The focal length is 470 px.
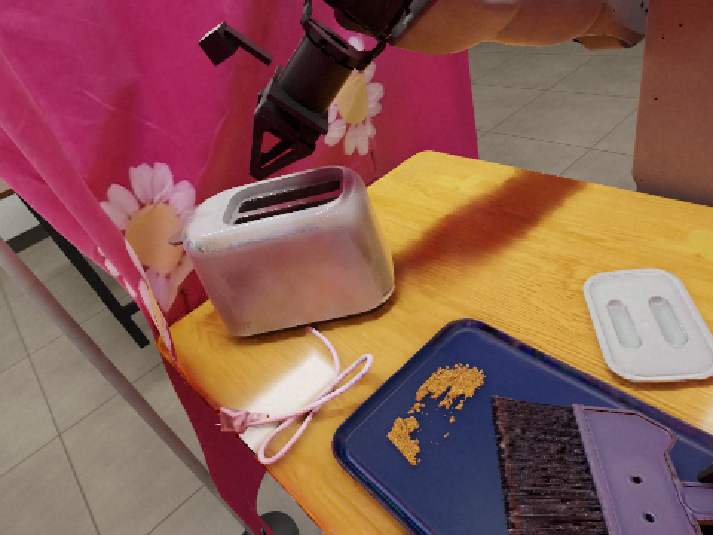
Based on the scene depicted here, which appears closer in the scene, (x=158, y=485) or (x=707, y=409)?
(x=707, y=409)

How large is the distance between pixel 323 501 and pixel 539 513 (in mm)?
205

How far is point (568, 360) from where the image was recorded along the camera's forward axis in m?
0.477

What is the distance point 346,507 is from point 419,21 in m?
0.457

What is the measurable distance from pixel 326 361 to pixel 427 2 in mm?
402

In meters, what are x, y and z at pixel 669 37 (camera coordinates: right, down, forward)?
(0.375, -0.275, 0.546)

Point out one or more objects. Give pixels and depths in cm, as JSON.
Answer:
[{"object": "toaster power cord", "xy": [317, 404], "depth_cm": 49.6}, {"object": "toaster lid", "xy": [643, 329], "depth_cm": 46.9}, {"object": "crumbs", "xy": [446, 378], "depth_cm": 49.5}]

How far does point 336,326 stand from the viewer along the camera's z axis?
2.008 ft

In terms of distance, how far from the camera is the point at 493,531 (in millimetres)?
372

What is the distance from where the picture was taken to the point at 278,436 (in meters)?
0.504

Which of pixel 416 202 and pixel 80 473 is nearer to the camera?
pixel 416 202

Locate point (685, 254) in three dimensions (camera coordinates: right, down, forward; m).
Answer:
(0.393, -0.015, 0.544)

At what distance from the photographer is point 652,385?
0.430m

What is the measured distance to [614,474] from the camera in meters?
0.325

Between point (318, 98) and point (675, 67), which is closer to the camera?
point (318, 98)

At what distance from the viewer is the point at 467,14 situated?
0.450m

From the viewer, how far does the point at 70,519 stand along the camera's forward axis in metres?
1.396

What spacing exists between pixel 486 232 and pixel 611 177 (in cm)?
162.5
